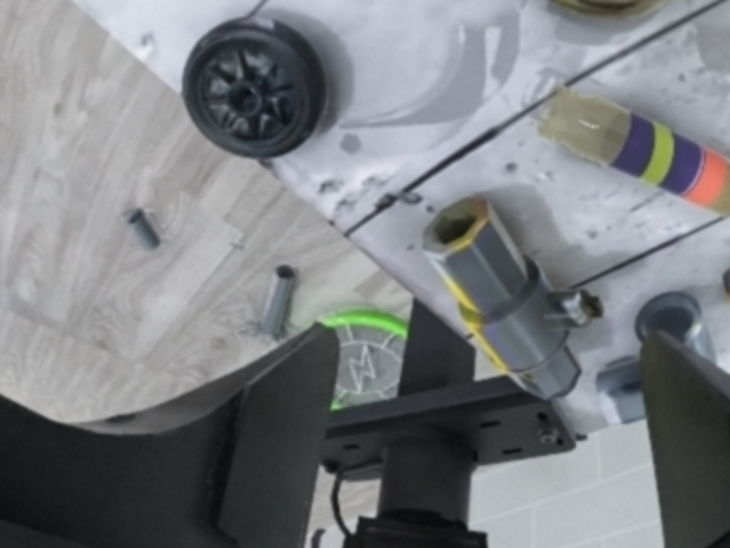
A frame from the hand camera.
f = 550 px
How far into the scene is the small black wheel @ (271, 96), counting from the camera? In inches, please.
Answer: About 7.8 inches.
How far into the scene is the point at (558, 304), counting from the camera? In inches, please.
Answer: About 8.7 inches.
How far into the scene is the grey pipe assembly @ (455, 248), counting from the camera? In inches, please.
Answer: About 8.2 inches.
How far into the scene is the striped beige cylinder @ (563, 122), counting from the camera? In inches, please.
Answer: About 6.9 inches.
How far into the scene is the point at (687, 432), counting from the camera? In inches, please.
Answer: About 3.9 inches.
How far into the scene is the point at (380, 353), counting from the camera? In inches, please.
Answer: About 32.5 inches.
